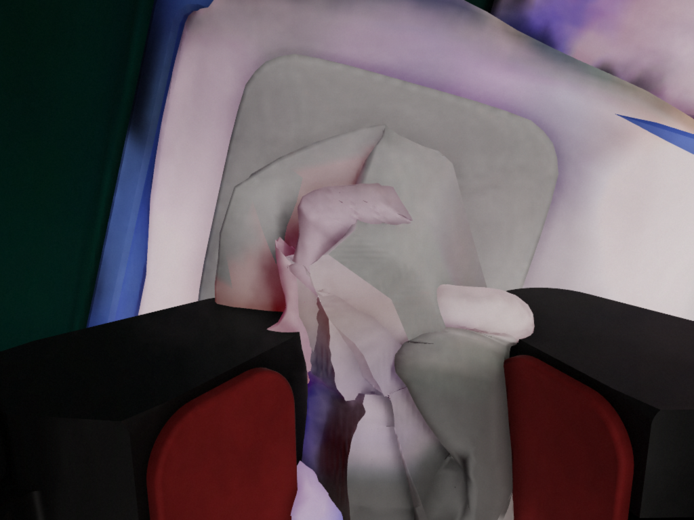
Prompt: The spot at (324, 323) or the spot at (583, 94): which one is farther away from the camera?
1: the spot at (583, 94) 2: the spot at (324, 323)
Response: 1

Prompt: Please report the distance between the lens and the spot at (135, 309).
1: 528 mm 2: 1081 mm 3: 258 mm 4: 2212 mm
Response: 3

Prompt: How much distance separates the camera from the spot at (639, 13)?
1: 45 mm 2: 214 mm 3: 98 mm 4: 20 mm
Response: 2

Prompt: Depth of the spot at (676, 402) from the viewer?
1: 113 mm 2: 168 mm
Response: 1

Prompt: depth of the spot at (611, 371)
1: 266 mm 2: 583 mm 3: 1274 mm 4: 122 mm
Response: 4

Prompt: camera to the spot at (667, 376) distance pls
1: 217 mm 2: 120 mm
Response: 2

